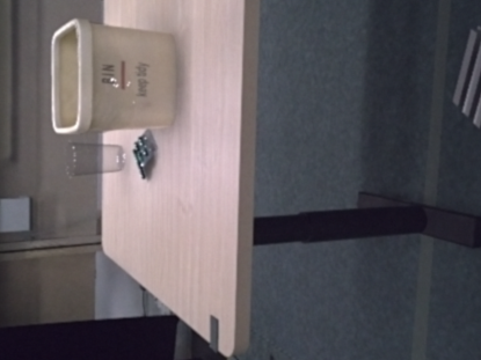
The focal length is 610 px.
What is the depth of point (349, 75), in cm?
149.9
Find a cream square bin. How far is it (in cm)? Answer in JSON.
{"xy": [145, 71], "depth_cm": 87.9}
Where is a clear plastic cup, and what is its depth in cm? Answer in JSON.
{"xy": [80, 164], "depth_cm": 109.6}
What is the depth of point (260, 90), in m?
1.891
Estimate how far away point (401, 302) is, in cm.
135.0
